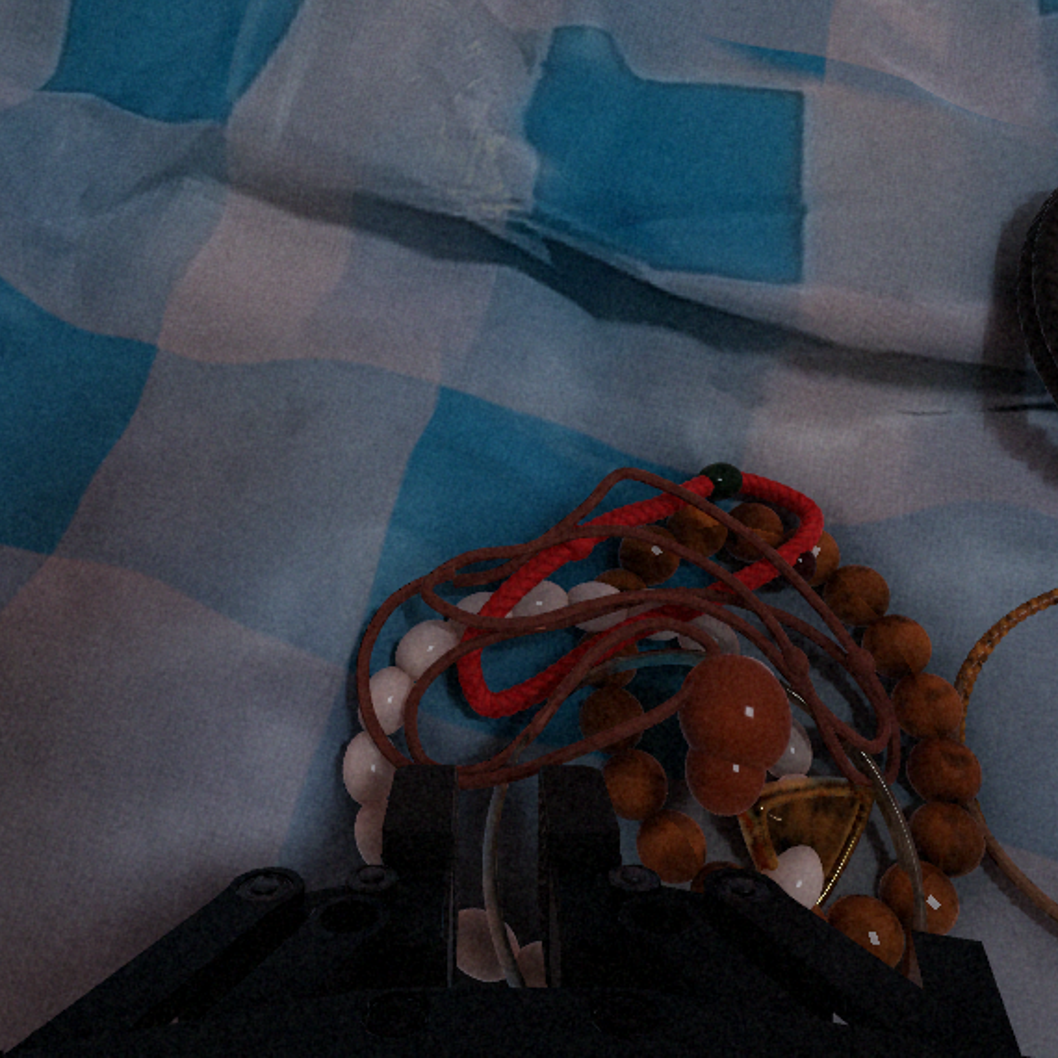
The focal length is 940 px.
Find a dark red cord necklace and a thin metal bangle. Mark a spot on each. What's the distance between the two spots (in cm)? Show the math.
Dark red cord necklace: pixel (743, 715), depth ≈ 12.2 cm
Thin metal bangle: pixel (858, 760), depth ≈ 14.0 cm
Offset in the image plane ≈ 2.5 cm
Depth offset = 14.0 - 12.2 = 1.8 cm
Total distance = √(offset in the image plane² + depth offset²) = √(2.5² + 1.8²) = 3.1 cm
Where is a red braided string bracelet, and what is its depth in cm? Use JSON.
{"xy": [799, 550], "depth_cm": 15.3}
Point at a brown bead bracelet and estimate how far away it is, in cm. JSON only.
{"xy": [960, 780], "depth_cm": 13.9}
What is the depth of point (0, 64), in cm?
20.0
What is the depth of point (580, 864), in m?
0.100
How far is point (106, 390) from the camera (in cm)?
17.1
